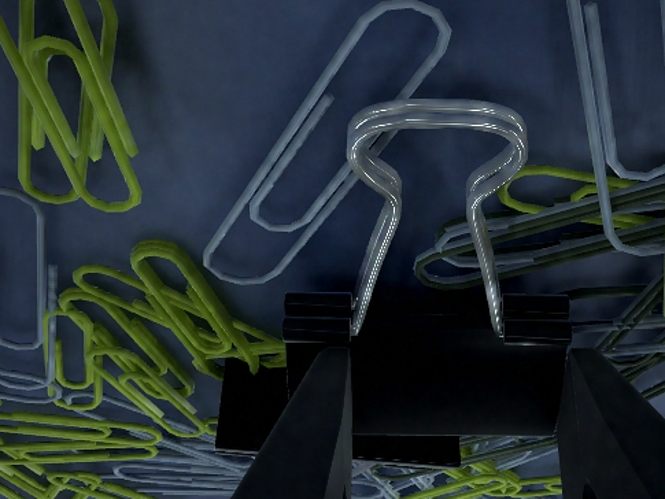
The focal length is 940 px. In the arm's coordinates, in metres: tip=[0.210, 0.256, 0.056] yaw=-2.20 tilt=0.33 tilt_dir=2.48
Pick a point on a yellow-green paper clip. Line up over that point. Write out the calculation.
Yellow-green paper clip: at (95, 425)
Spot straight below the gripper: (454, 327)
Offset right in the picture ≈ -0.052 m
Offset up in the picture ≈ -0.032 m
Picture right, in the arm's axes = (cos(yaw), sin(yaw)) = (cos(-2.20), sin(-2.20)) = (-0.589, -0.808)
Picture up, in the arm's axes = (-sin(yaw), cos(yaw)) = (0.808, -0.589)
Move = offset right × picture right + offset up × picture up = -0.052 × (-0.589, -0.808) + (-0.032) × (0.808, -0.589) = (0.005, 0.061) m
Goal = tip + move = (0.210, 0.256) + (0.005, 0.061) = (0.215, 0.317) m
Distance to move = √(0.005² + 0.061²) = 0.061 m
Lined up before the move (within 0.02 m)? 0.061 ≥ 0.02, so no
